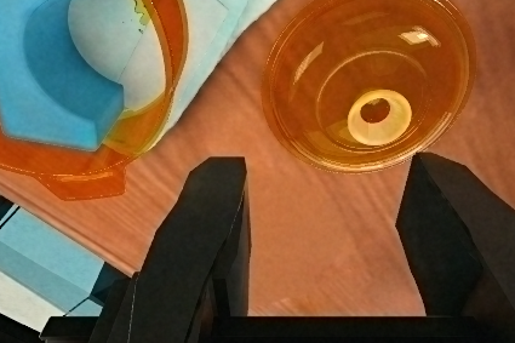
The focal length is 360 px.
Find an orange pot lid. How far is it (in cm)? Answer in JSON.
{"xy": [373, 87], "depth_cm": 13.5}
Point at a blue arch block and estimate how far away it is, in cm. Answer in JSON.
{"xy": [27, 87], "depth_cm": 11.1}
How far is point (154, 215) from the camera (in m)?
0.197
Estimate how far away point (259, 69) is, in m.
0.148
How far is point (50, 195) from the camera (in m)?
0.188
